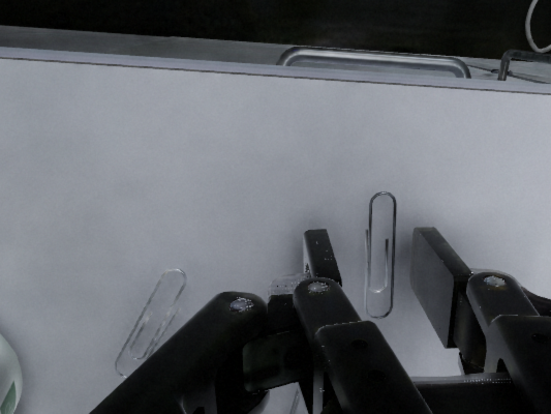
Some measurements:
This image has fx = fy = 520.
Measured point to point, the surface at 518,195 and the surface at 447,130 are 3.4 cm apart.
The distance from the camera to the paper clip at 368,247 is 17.8 cm.
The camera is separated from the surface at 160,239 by 17.7 cm.
